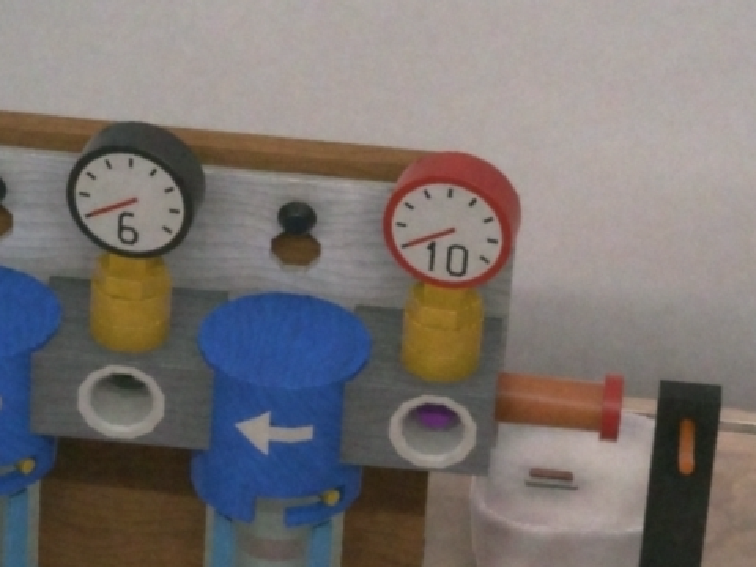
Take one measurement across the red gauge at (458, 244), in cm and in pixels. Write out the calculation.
Actual size ~ 4.8 cm
Endpoints: (384, 211), (503, 265)
Size in the image = sqrt((503 - 384)**2 + (265 - 211)**2) = 131 px
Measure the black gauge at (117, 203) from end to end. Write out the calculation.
Actual size ~ 4.8 cm
Endpoints: (67, 181), (187, 234)
Size in the image = sqrt((187 - 67)**2 + (234 - 181)**2) = 131 px
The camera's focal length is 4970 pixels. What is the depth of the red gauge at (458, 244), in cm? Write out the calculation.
Distance = focal length * actual size / size in the image = 4970 * 4.8 / 131 = 182.1 cm
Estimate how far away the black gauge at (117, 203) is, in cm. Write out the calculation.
Distance = focal length * actual size / size in the image = 4970 * 4.8 / 131 = 182.1 cm
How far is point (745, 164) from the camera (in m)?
2.139
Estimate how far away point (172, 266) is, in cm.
187.1
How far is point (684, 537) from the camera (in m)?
1.933
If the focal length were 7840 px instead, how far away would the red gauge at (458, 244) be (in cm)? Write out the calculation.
Distance = focal length * actual size / size in the image = 7840 * 4.8 / 131 = 287.3 cm
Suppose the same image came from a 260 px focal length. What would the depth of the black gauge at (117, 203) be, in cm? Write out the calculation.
Distance = focal length * actual size / size in the image = 260 * 4.8 / 131 = 9.5 cm
